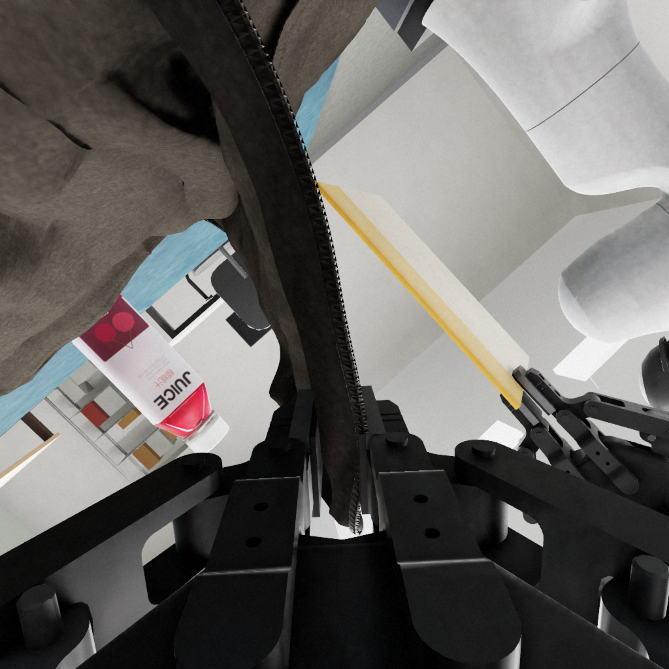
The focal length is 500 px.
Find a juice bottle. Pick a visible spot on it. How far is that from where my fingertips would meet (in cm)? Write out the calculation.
Where the fingertips would meet: at (336, 425), depth ≈ 15.2 cm
Juice bottle: at (188, 413), depth ≈ 46.6 cm
Forward = object depth - fingertip depth = 46.6 - 15.2 = 31.4 cm
Right of the fingertips ≈ -13.7 cm
Down from the fingertips ≈ 4.6 cm
Distance = √(forward² + right² + down²) = √(31.4² + (-13.7)² + 4.6²) = 34.6 cm
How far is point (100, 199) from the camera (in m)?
0.22
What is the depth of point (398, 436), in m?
0.11
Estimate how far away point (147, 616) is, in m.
0.07
